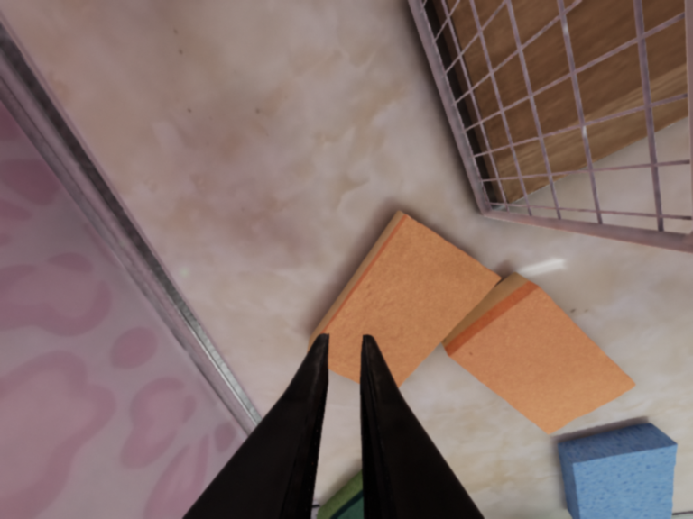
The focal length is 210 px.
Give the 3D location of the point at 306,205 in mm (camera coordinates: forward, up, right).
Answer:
(126, 32, -24)

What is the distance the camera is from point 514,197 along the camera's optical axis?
0.351 ft

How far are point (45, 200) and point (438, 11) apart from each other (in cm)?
28.2

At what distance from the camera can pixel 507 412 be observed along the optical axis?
0.179 meters

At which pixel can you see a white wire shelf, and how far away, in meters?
(424, 29), 0.091 meters

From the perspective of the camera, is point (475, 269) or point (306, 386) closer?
point (306, 386)

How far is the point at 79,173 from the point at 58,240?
0.064m

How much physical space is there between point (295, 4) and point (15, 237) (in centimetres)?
22.7

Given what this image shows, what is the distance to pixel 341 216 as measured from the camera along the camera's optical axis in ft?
0.418

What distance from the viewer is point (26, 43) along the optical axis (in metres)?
0.104

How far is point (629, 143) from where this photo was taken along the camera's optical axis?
9.8cm

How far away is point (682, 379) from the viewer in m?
0.163

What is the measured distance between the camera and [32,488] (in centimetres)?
12.2

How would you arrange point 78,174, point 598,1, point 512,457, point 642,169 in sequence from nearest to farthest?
1. point 598,1
2. point 642,169
3. point 78,174
4. point 512,457

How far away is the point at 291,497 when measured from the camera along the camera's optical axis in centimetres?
3.7

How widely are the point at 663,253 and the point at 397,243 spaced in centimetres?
17.0

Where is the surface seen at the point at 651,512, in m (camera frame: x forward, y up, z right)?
(0.192, -0.232, 0.279)

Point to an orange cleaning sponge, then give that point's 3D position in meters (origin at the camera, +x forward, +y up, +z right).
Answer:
(522, 327), at (0.127, -0.041, 0.107)

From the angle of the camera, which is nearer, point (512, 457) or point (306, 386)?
point (306, 386)
